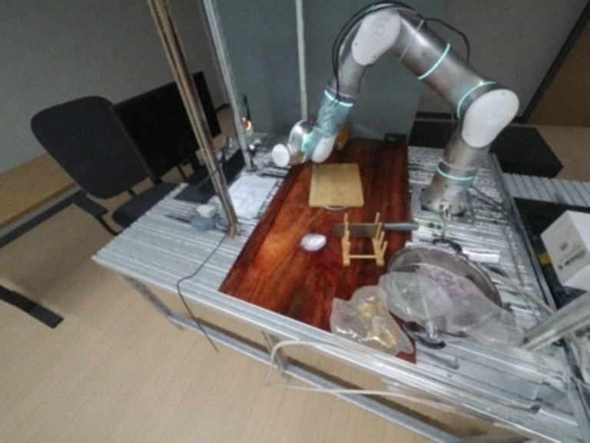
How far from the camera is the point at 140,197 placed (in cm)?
167.4

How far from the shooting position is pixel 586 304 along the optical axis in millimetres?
434

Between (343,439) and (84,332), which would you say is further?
(84,332)

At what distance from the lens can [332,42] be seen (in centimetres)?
116.6

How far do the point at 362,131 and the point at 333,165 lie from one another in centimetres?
38.8

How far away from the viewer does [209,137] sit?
68.3 centimetres

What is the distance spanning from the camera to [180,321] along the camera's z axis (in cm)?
127.9

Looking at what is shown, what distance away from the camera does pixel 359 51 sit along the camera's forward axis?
62.2 centimetres

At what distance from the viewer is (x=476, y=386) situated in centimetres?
52.6

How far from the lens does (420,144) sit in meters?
1.45

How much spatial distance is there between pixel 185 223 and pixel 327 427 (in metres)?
1.13

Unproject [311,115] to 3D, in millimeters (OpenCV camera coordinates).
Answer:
(105, -672, 1459)

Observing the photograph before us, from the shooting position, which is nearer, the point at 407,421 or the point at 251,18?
the point at 407,421

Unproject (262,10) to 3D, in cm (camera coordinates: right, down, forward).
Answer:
(-16.8, -108.4, 117.9)

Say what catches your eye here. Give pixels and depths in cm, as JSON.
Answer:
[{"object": "purple onion", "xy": [308, 242], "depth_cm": 82.4}, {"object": "wooden cutting board", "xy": [329, 187], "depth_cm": 108.4}, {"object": "mouse mat", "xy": [192, 194], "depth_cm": 116.4}, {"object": "white sheet", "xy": [246, 198], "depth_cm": 110.0}, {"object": "clear plastic bag", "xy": [492, 328], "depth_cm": 50.1}]

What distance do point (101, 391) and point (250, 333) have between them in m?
0.83

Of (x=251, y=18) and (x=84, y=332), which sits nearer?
(x=251, y=18)

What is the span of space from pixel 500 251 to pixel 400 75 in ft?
3.06
